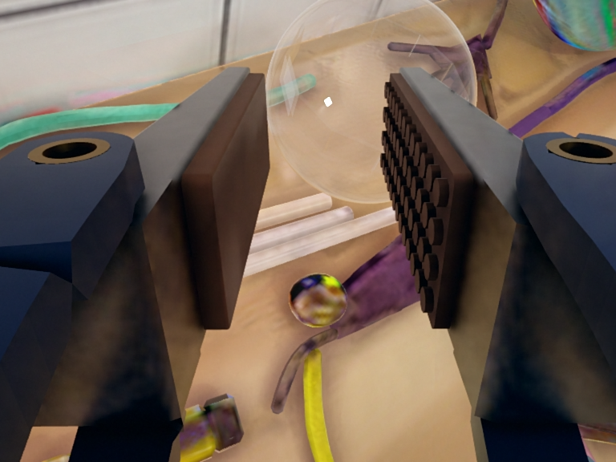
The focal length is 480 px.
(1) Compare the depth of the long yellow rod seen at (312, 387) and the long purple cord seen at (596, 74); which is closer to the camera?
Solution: The long yellow rod
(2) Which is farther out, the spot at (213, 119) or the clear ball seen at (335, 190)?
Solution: The clear ball seen at (335, 190)
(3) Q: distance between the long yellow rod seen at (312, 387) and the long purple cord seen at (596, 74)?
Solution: Roughly 26.5 cm
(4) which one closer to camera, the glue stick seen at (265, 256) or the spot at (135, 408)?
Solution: The spot at (135, 408)
